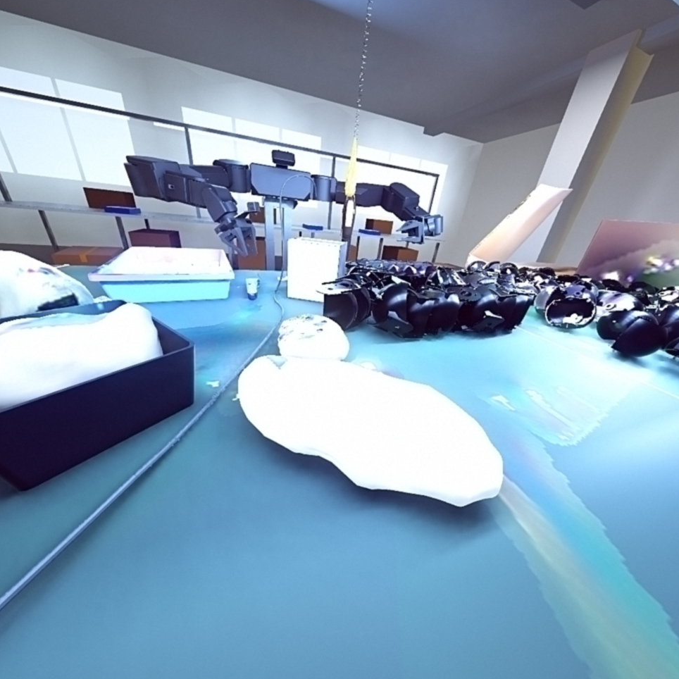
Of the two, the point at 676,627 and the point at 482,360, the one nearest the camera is the point at 676,627.
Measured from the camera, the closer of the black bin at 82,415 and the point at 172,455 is the black bin at 82,415.
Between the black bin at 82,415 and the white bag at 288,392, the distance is 15.4 cm.
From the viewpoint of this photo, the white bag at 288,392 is 22.9 cm away.
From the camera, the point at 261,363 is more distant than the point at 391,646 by 12.7 cm.
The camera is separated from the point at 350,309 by 49.0 cm.
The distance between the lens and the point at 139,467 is 19.9 cm.
